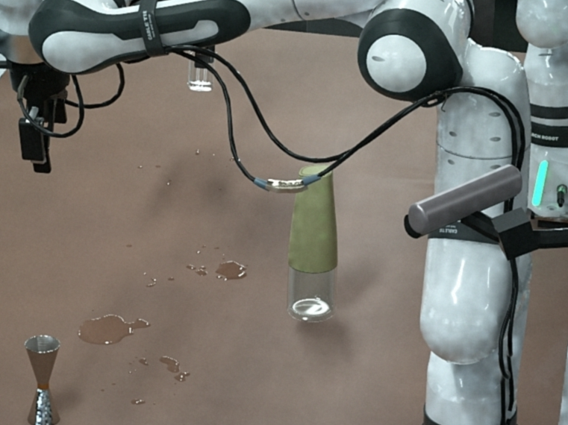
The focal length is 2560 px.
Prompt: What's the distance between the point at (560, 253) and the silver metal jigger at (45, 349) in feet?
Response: 3.1 feet

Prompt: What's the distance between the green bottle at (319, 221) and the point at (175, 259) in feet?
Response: 1.1 feet

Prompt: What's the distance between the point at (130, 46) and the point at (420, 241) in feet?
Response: 3.8 feet

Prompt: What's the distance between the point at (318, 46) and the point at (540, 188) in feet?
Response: 2.8 feet

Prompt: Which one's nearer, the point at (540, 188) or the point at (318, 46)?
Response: The point at (540, 188)

